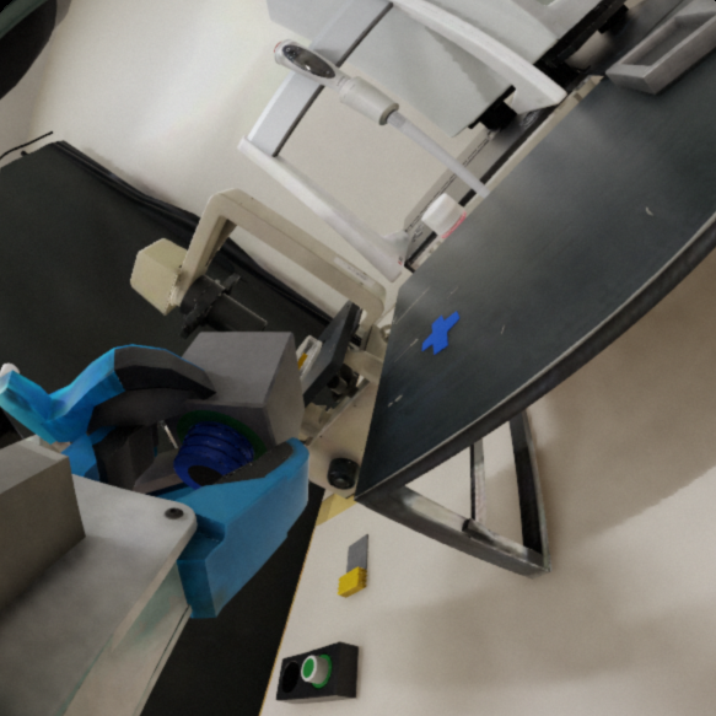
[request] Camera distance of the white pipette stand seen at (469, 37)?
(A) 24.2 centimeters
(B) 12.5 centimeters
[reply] A
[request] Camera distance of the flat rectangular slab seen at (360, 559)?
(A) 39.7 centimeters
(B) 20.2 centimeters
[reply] A
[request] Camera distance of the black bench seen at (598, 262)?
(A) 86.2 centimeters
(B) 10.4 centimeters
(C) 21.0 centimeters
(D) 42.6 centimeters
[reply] B
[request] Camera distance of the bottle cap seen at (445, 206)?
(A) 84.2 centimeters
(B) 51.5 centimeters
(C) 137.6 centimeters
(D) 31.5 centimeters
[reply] D
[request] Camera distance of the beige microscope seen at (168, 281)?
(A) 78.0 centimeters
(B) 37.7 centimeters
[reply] B
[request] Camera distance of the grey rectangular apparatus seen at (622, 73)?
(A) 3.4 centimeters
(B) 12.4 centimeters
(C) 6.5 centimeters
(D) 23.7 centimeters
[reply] B
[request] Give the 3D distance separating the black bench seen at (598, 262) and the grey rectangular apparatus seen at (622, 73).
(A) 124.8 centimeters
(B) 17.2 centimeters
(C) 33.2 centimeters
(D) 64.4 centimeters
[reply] B
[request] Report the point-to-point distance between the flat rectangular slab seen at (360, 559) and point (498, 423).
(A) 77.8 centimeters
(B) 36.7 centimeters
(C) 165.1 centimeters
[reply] B
